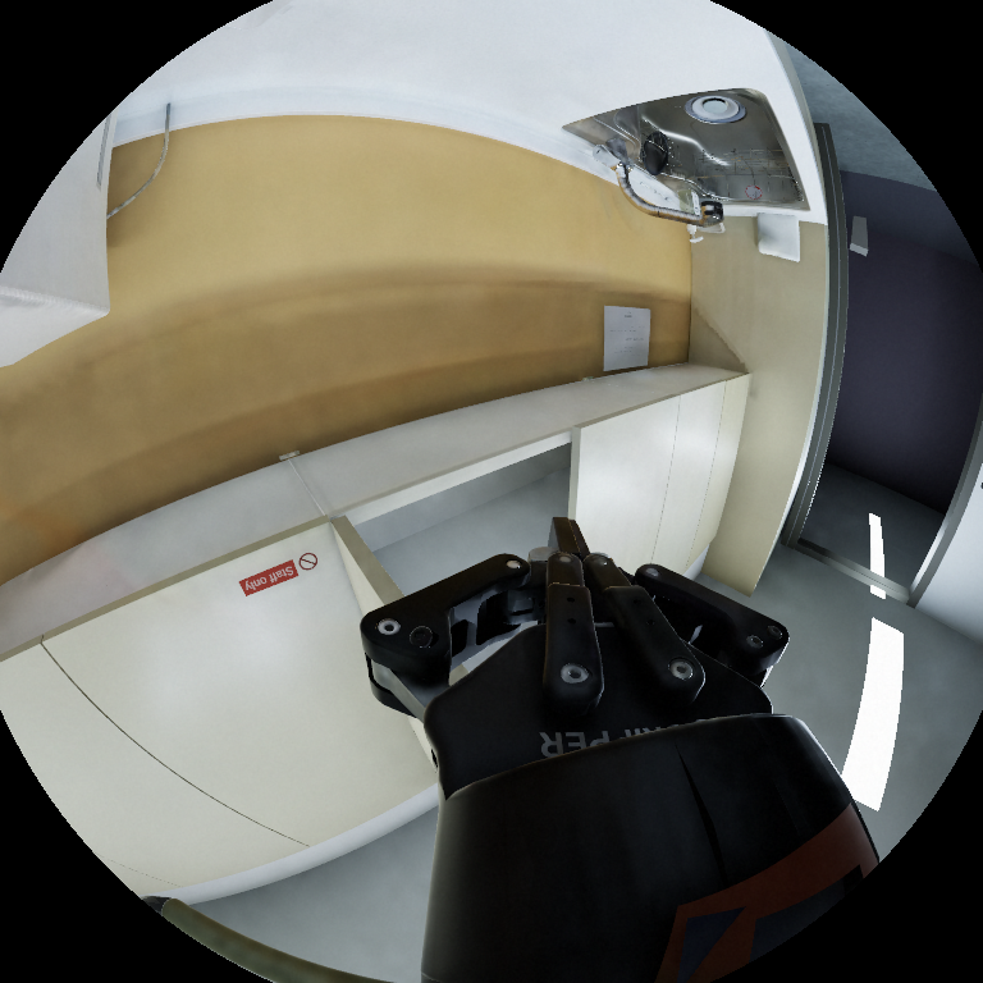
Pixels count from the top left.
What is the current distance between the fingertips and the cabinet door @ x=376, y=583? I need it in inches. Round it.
7 inches
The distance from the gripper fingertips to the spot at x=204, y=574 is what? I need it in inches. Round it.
14 inches
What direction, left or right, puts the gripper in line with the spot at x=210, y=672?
Left
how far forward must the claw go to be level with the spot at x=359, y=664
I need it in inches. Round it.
8 inches
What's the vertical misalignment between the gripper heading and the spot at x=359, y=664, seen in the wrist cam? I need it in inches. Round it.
Down 12 inches
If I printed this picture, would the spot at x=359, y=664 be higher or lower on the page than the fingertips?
Lower
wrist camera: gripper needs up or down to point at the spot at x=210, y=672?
Down
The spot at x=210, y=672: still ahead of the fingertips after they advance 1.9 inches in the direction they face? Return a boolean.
True
